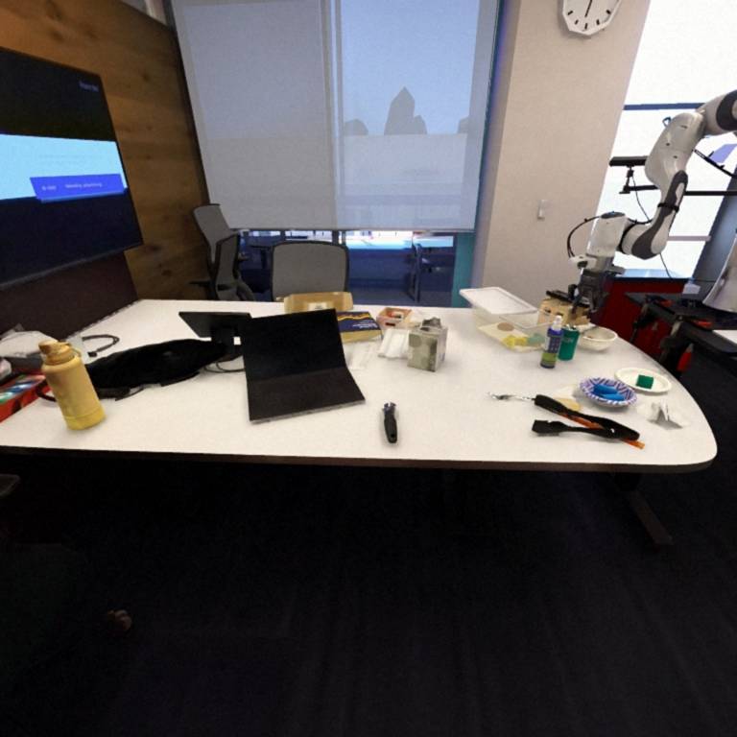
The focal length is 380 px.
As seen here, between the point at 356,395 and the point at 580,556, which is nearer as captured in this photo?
the point at 356,395

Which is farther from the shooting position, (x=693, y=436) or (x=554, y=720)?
(x=554, y=720)

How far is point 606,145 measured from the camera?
2.40 m

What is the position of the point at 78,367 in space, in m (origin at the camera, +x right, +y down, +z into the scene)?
(-0.776, -0.004, 1.014)

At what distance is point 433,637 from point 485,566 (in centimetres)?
34.9

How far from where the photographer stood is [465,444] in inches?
39.01

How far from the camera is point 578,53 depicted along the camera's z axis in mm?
2202

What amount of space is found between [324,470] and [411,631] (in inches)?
33.71

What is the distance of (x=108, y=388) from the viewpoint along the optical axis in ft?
4.02

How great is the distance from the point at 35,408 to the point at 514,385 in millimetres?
1509

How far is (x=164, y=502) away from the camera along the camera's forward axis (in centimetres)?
178.2

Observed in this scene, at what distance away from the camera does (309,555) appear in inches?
60.82

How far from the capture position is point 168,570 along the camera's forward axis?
1495mm

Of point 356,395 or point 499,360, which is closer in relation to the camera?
point 356,395

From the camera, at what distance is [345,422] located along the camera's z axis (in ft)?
3.55

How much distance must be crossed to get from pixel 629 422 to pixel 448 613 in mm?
885

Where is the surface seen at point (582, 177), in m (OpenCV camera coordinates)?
(1.409, -1.257, 2.493)
